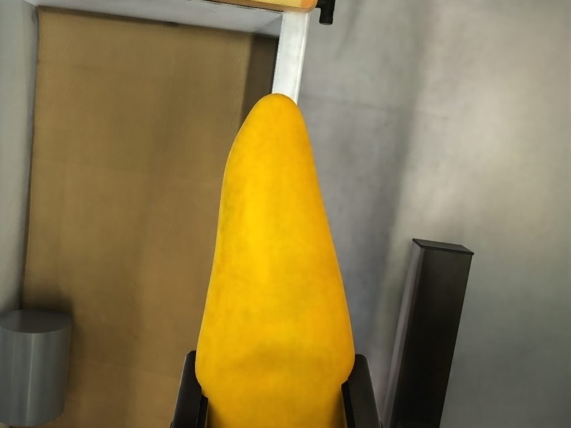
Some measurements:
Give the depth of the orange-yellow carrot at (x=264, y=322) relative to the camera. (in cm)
12.2 cm.
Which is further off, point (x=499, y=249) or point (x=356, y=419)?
Point (x=499, y=249).
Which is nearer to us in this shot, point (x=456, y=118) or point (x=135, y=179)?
Point (x=135, y=179).
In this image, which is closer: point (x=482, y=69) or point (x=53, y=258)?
Point (x=53, y=258).
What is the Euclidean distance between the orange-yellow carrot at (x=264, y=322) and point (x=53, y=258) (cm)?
29.3 cm.
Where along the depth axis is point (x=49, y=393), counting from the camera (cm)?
35.7 cm.
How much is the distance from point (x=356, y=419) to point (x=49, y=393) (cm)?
29.8 cm.
